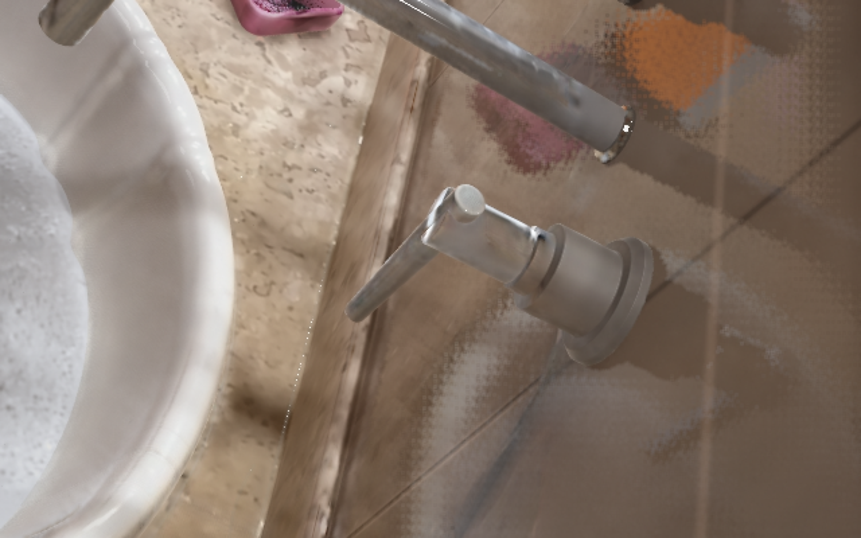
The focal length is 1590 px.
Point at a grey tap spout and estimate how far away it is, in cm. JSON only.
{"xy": [544, 86], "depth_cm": 62.6}
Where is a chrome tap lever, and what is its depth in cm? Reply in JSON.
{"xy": [456, 229], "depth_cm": 54.9}
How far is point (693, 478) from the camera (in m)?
0.47
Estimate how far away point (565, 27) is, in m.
0.77
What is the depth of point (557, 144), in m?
0.71
